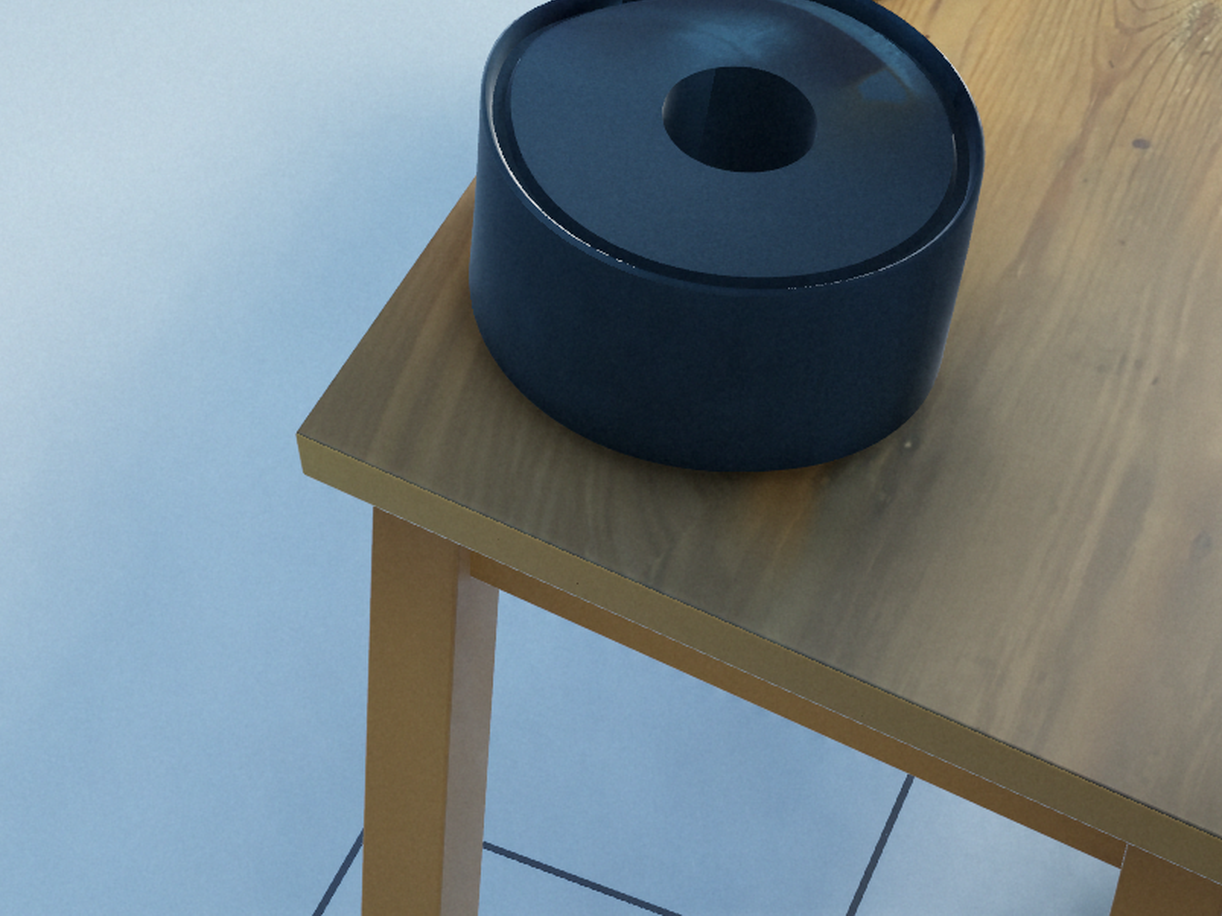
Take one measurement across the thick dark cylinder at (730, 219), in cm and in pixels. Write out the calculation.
Actual span ~ 18.8 cm
Endpoints: (474, 203), (970, 235)
Span in the image = sqrt((970 - 474)**2 + (235 - 203)**2) = 497 px
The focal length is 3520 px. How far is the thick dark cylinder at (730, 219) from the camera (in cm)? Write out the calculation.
Depth = focal length * actual span / span in the image = 3520 * 18.8 / 497 = 133.2 cm
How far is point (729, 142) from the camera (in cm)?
140.1
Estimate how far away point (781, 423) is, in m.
1.324
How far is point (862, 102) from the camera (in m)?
1.368
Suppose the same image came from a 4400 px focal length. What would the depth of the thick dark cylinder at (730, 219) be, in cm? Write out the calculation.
Depth = focal length * actual span / span in the image = 4400 * 18.8 / 497 = 166.4 cm
